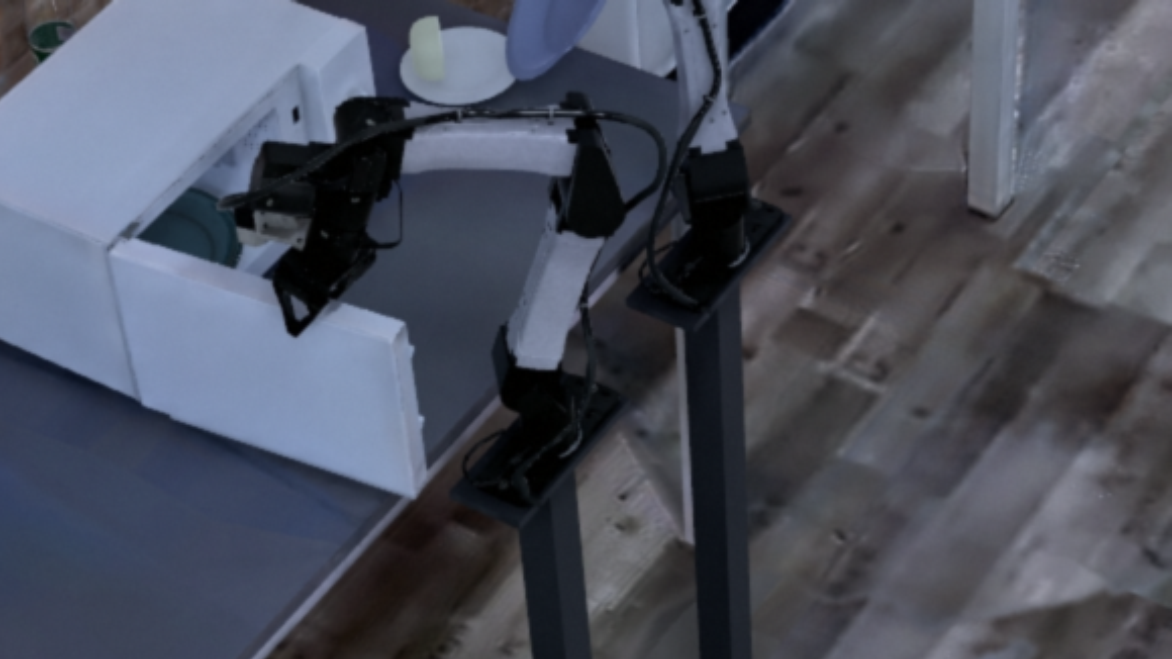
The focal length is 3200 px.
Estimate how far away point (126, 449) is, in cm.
366.1
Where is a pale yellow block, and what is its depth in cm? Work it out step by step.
Location: (427, 63)
Endpoints: (422, 18), (430, 80)
Size in pixels = sqrt((430 - 422)**2 + (80 - 18)**2) = 63 px
True size ~ 8.0 cm
Distance from the camera = focal length * true size / size in pixels = 3200 * 8.0 / 63 = 406.3 cm
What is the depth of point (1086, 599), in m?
4.421
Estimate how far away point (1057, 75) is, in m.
5.241
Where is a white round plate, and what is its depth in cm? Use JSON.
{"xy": [477, 65], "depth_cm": 411.6}
